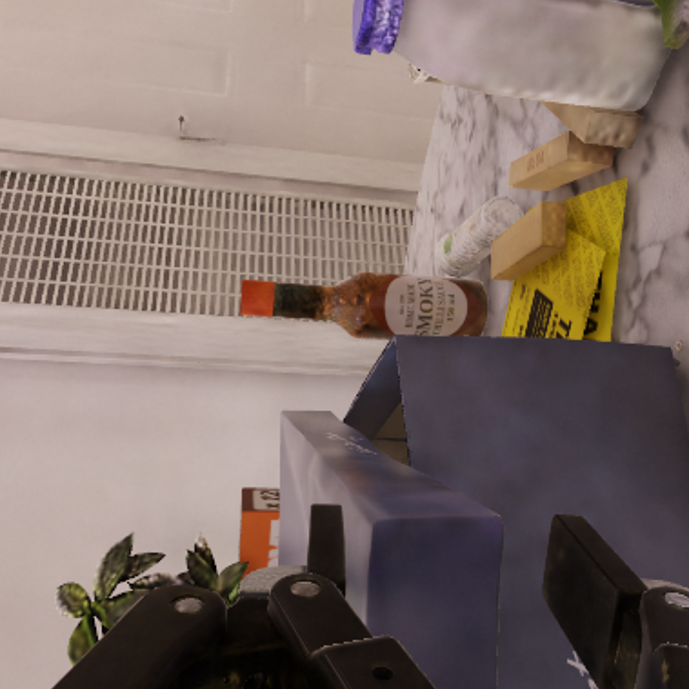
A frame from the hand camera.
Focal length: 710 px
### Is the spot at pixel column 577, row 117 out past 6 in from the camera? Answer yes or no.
yes

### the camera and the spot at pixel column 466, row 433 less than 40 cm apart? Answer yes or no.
yes

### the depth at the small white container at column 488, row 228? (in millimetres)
Approximately 458 mm.

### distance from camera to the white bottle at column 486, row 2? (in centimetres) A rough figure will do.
The depth is 29 cm.

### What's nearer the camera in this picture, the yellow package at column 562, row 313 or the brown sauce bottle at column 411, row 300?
Going with the yellow package.

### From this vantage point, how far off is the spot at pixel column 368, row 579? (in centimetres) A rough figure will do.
About 16 cm.

